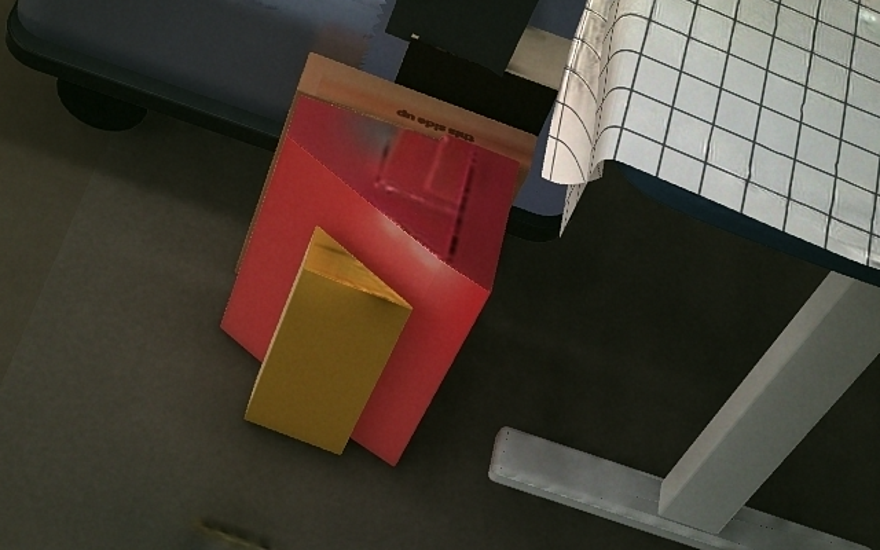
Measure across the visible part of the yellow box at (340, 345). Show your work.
Real size ≈ 12.5 cm
Edges: (279, 322), (386, 363)
Size in pixels = √((386 - 279)² + (363 - 322)²) = 115 px
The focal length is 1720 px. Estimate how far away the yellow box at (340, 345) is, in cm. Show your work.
Distance from the camera = focal length · real size / size in pixels = 1720 · 12.5 / 115 = 187.0 cm
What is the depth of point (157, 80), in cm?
206.2
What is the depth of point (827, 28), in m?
1.596
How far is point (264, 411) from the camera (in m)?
2.004
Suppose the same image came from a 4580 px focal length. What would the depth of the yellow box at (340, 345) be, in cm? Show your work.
Distance from the camera = focal length · real size / size in pixels = 4580 · 12.5 / 115 = 497.8 cm
